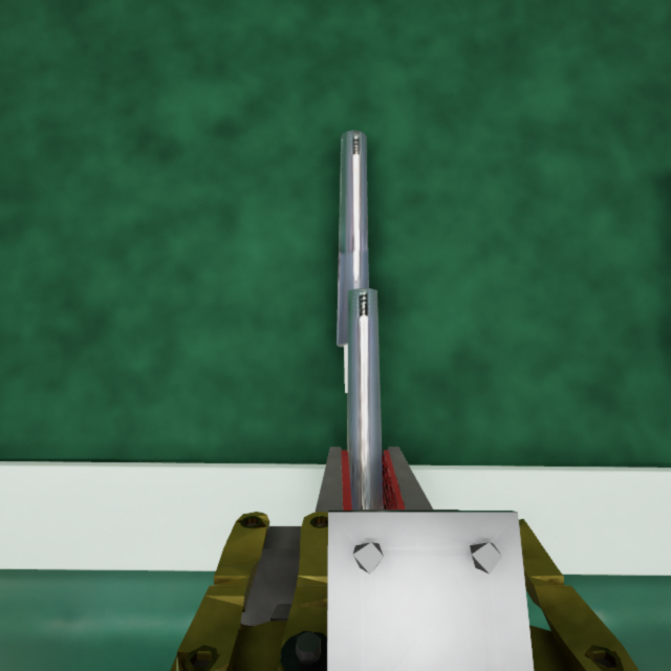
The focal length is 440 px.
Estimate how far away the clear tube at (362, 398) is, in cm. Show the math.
Physical span ≈ 1.4 cm
Opposite edges: (347, 399), (380, 398)
Span in the image = √((380 − 347)² + (399 − 398)²) = 33 px
Distance from the camera = focal length × physical span / span in the image = 440 × 1.4 / 33 = 18.7 cm
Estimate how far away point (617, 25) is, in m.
0.250
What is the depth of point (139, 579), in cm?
20.3
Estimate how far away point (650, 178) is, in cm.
23.7
